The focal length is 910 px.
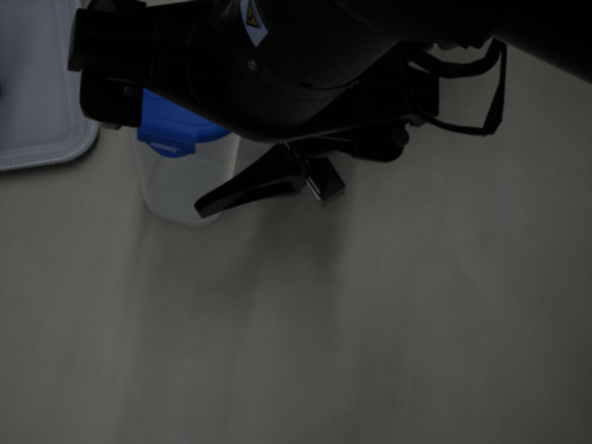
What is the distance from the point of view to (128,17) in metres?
0.37

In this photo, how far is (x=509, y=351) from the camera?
0.66 metres

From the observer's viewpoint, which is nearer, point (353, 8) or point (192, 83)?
point (353, 8)

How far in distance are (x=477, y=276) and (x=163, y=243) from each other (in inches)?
9.29

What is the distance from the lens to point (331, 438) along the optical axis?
62.6 centimetres

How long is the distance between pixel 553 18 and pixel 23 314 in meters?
0.49

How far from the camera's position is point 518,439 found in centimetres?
64.0

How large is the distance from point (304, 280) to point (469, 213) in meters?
0.14

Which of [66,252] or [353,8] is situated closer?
[353,8]

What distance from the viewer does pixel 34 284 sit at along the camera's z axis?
642 mm

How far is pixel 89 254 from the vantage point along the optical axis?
65.4cm

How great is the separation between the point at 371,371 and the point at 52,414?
0.22 metres

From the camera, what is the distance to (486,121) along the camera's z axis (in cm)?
37.7

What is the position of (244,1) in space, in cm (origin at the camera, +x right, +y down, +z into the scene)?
(-1.8, -7.8, 31.9)

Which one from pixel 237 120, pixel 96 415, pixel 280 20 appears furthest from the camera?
pixel 96 415

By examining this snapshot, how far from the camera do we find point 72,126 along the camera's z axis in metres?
0.69

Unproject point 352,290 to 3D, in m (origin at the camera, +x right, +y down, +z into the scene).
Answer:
(0.042, 0.050, 0.666)

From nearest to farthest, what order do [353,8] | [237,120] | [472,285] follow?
[353,8]
[237,120]
[472,285]

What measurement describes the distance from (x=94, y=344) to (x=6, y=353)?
59 mm

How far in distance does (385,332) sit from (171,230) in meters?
0.17

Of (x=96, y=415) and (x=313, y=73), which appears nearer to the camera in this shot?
(x=313, y=73)

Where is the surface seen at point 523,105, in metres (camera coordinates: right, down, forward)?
(0.185, -0.095, 0.738)

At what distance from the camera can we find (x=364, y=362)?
64.8cm
